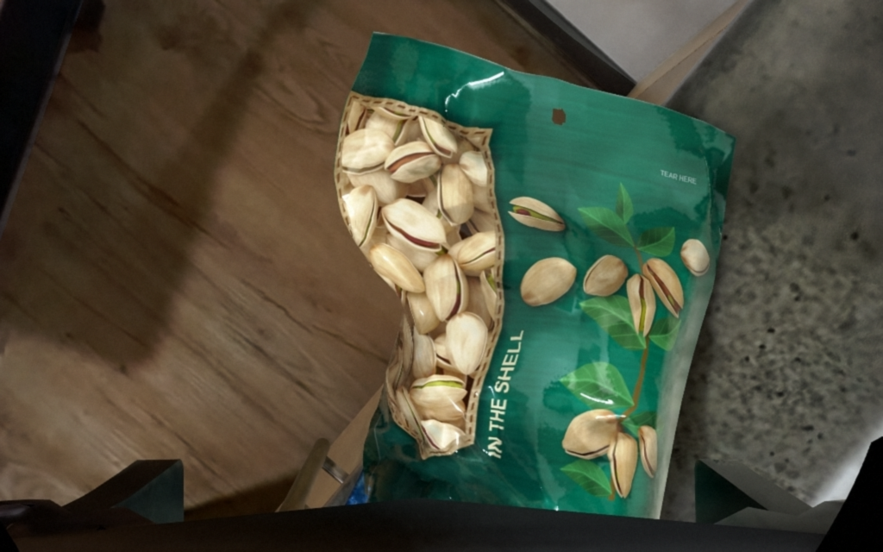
### Is the fingertip distance to the green sachet seen at (502, 348) shorter than 7 centimetres?
No

### What's the remaining forward stroke to pixel (332, 473)? A rough figure will do. Say it as you would aloud.
Forty-three centimetres

### Is pixel (882, 373) beyond where the jaws end up after a 30 centimetres advance along their pointing direction?
No

### Should the end effector go left or right so it's aligned with pixel (882, 373)?
Right

### Let me know the depth of pixel (503, 91). A rough figure will do. Say it as you would aloud.
Twenty-seven centimetres

